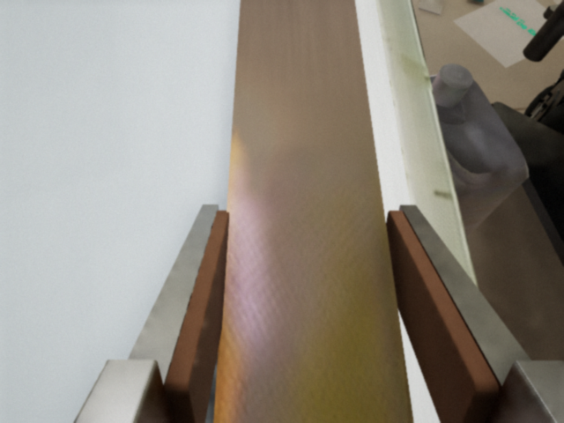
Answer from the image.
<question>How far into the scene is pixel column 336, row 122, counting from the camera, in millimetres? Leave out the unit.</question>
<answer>98</answer>
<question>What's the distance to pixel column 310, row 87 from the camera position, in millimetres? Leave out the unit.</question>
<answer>103</answer>
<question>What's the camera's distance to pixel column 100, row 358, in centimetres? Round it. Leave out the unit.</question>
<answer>10</answer>
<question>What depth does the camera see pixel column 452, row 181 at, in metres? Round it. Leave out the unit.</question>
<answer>0.17</answer>
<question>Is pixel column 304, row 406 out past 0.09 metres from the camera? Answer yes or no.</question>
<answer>no</answer>
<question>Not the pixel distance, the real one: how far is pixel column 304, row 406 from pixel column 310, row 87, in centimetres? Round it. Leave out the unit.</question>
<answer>8</answer>
